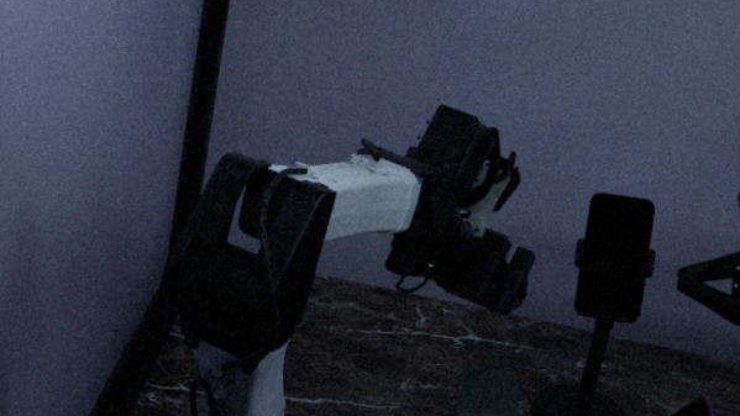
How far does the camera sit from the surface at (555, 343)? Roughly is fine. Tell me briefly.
Estimated at 7 feet.
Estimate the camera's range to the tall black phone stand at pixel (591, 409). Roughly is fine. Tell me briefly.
About 6 feet from the camera.
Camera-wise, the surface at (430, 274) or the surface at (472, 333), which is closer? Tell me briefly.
The nearer one is the surface at (430, 274).
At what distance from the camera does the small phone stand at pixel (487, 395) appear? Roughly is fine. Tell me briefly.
About 6 feet from the camera.
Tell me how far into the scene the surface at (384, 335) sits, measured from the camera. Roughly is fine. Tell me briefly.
Its depth is about 6 feet.
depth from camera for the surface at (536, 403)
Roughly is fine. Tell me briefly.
About 6 feet.
